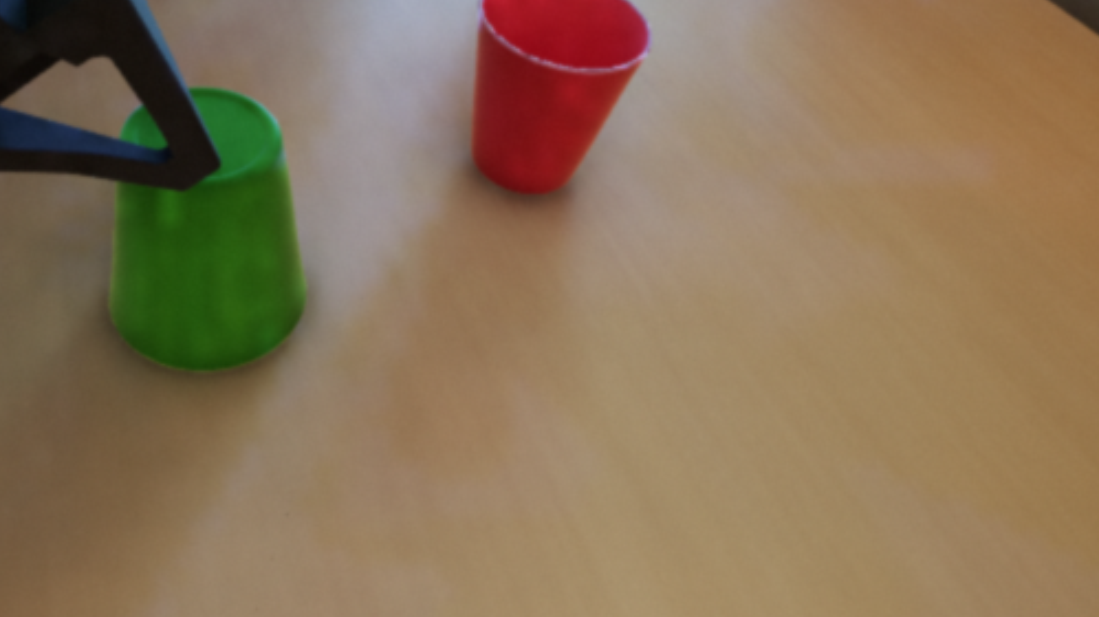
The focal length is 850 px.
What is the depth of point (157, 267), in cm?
28.6
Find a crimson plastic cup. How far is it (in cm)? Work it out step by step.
Position in the image: (578, 29)
Edges: (473, 78), (625, 87)
Size in the image = √((625 − 473)² + (87 − 78)²) = 152 px
Real size ≈ 6.6 cm
Depth = focal length × real size ÷ size in the image = 850 × 6.6 ÷ 152 = 36.9 cm
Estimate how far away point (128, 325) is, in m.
0.312
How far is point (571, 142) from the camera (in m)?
0.379
